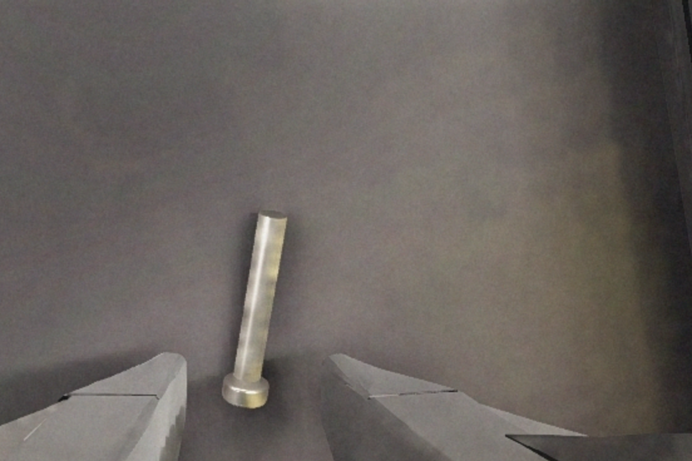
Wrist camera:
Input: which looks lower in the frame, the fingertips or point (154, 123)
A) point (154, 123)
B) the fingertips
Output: B) the fingertips
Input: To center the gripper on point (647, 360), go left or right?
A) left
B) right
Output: B) right
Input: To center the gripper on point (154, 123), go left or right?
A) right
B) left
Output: B) left
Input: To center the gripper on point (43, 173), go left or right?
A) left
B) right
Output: A) left
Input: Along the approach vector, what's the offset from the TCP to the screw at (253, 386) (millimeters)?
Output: 8 mm
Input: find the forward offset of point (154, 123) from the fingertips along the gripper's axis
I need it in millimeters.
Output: 19 mm
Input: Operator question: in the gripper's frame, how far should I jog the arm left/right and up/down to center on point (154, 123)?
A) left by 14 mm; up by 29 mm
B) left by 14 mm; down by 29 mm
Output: A) left by 14 mm; up by 29 mm
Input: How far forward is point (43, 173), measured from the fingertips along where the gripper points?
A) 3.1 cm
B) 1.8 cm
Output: B) 1.8 cm
